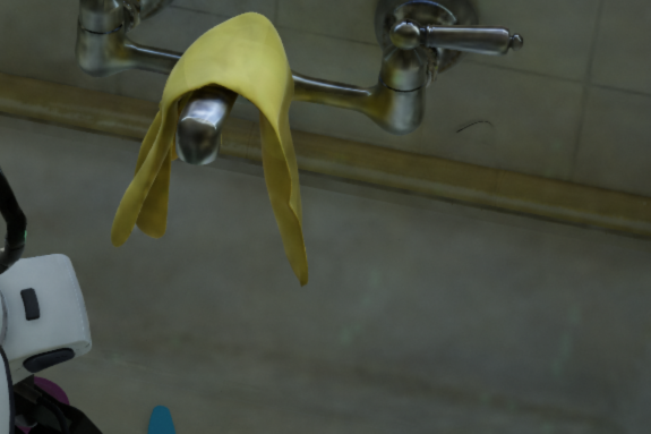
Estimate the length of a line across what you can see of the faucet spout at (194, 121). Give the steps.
Actual size: about 2.7 cm
Endpoints: (179, 116), (221, 130)
Apparent size = sqrt((221 - 179)^2 + (130 - 116)^2) = 44 px
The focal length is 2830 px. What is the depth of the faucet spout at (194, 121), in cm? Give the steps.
Distance = focal length * actual size / apparent size = 2830 * 2.7 / 44 = 173.7 cm
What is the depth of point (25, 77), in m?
2.034
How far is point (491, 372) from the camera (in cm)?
201.2
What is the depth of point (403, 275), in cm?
200.6
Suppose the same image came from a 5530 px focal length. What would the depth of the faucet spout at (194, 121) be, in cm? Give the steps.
Distance = focal length * actual size / apparent size = 5530 * 2.7 / 44 = 339.3 cm
